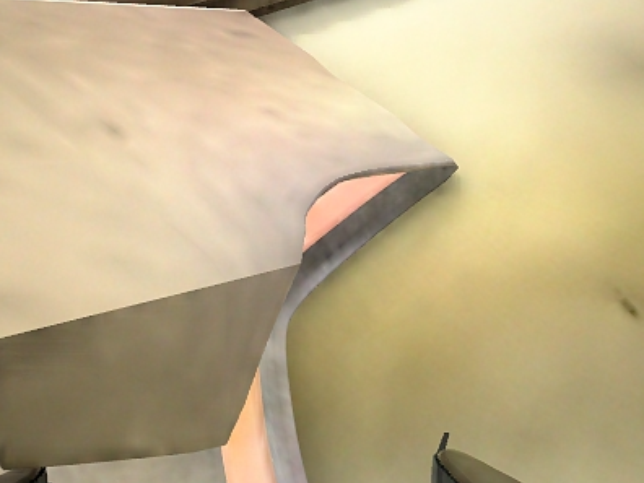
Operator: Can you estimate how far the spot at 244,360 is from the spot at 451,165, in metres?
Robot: approx. 0.105 m
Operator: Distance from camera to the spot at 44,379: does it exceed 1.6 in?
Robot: yep
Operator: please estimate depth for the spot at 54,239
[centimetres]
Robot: approx. 10.7 cm
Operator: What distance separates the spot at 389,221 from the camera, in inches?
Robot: approx. 7.7 in
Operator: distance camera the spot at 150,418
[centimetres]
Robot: approx. 10.4 cm
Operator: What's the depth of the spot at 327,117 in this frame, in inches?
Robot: approx. 7.5 in
